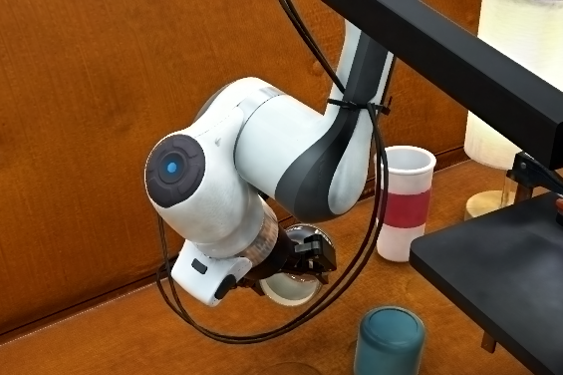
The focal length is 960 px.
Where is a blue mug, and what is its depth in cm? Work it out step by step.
Position in the image: (398, 355)
Opposite edges: (356, 344), (421, 357)
Apparent span = √((421 - 356)² + (357 - 344)²) = 66 px
Real span ≈ 8.1 cm
Depth = focal length · real span / apparent span = 960 · 8.1 / 66 = 117.8 cm
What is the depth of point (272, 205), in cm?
151.8
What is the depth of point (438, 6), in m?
1.62
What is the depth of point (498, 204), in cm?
152.6
